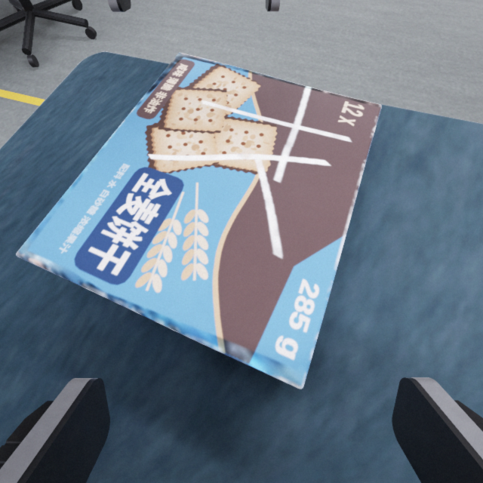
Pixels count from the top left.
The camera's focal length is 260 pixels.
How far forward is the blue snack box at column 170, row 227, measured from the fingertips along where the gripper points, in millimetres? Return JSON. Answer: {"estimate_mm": 57}
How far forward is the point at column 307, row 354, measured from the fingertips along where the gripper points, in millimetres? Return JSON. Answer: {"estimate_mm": 19}
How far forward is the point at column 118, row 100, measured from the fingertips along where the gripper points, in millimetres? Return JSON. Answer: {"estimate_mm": 200}
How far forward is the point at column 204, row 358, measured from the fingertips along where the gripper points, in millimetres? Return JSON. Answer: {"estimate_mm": 57}
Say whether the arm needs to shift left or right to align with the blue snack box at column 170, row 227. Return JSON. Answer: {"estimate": "left"}
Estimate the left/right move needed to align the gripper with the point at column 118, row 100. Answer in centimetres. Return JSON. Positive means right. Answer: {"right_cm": -11.4}
